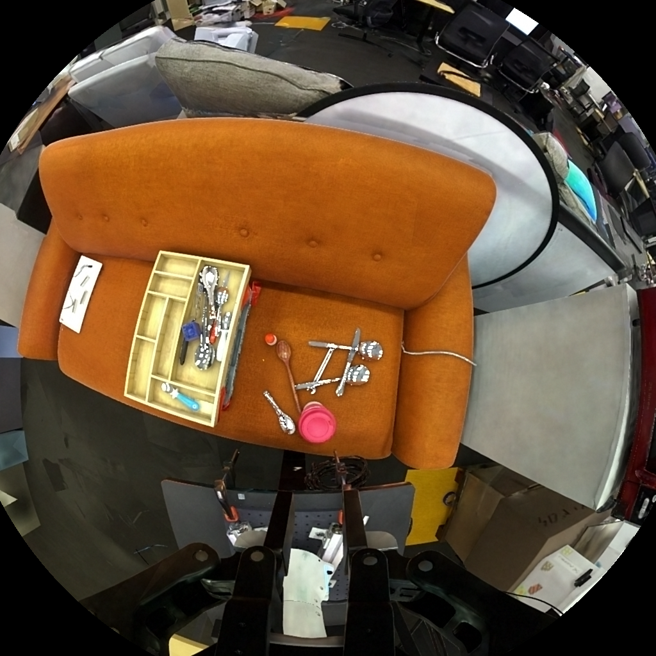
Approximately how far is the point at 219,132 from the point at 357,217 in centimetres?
38.4

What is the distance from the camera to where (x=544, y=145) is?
37.3 centimetres

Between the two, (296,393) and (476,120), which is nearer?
(476,120)

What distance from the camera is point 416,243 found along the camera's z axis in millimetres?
589

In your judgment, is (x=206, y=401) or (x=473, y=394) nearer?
(x=206, y=401)

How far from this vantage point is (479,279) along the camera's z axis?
1.016 metres

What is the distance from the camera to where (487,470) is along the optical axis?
1.160 metres

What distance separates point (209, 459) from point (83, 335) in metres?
0.869

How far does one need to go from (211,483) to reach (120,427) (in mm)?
641

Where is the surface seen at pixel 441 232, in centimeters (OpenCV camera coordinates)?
(27.9, -23.5, 55.5)

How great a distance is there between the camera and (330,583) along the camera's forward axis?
42.9 cm

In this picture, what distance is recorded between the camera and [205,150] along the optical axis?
1.444 feet

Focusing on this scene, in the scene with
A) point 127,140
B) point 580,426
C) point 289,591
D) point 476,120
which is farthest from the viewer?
point 127,140

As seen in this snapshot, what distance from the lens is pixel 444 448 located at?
2.200 ft

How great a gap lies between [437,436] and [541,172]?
0.818 metres

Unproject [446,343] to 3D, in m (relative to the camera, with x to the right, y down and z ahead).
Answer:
(0.358, 0.048, 0.717)

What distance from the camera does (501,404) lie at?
0.610 meters
